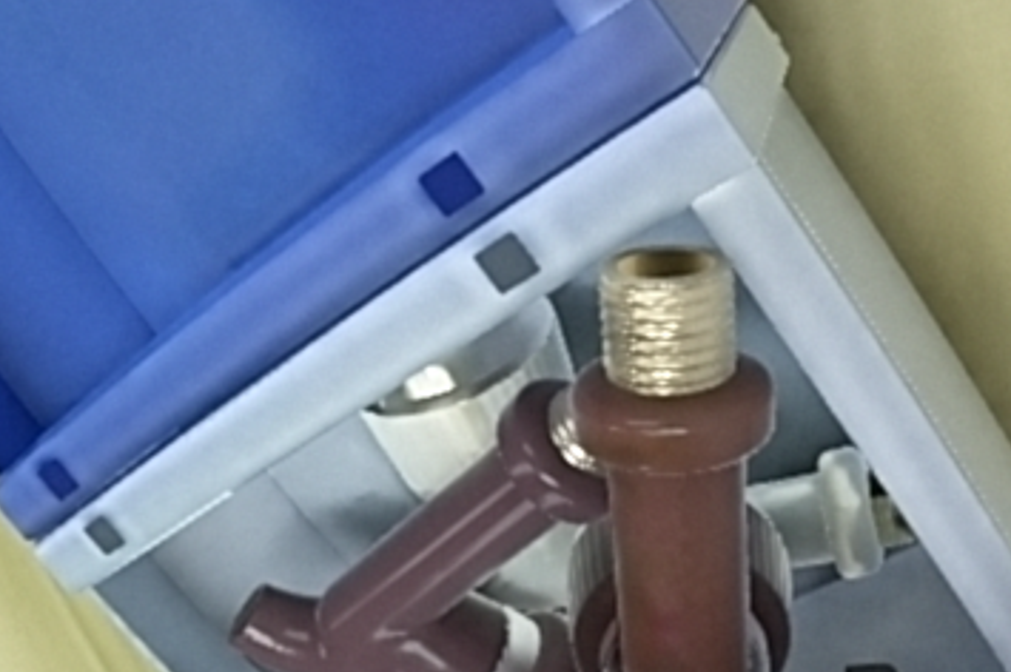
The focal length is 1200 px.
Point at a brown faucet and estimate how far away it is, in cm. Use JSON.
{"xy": [704, 553], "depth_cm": 14.3}
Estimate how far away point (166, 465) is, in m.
0.17
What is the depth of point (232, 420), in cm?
16.1
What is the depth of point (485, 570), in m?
0.20
